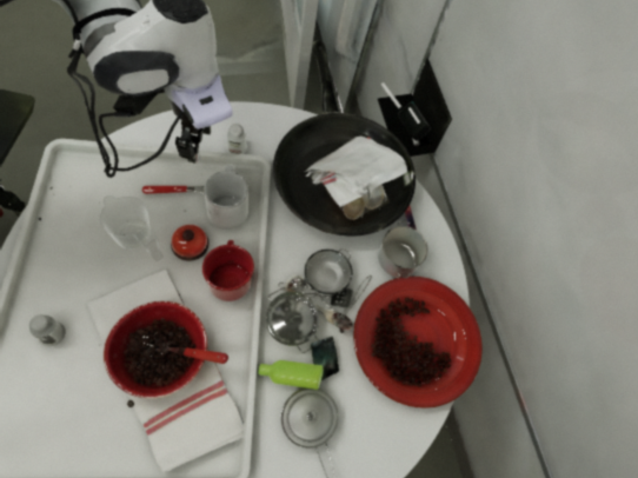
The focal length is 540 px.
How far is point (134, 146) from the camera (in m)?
1.128
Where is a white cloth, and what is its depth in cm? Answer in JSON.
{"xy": [360, 168], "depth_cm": 113.3}
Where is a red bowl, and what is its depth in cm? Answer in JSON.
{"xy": [118, 338], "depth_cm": 93.0}
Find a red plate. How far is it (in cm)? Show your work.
Location: (451, 318)
Edges: (387, 281), (448, 403)
Apparent size = √((448 - 387)² + (403 - 281)²) = 136 px
Real size ≈ 26.0 cm
Depth = focal length · real size / apparent size = 540 · 26.0 / 136 = 103.2 cm
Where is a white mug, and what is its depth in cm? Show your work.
Location: (231, 213)
Edges: (226, 165), (226, 229)
Apparent size = 229 - 165 = 64 px
Real size ≈ 12.9 cm
Depth = focal length · real size / apparent size = 540 · 12.9 / 64 = 108.8 cm
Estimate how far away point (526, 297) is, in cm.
116.1
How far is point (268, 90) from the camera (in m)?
2.212
